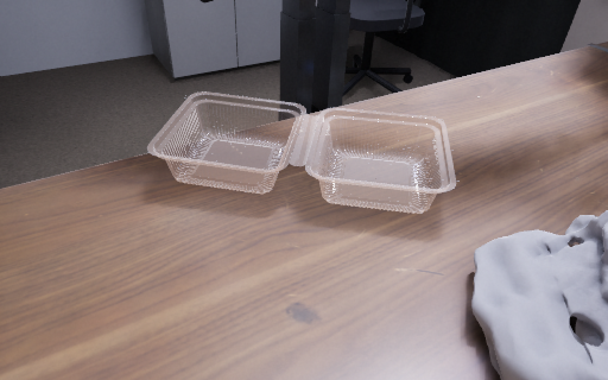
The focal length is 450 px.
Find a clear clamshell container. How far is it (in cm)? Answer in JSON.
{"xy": [346, 159], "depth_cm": 48.9}
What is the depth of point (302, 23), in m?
0.95
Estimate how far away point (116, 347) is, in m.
0.30
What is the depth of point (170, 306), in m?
0.33
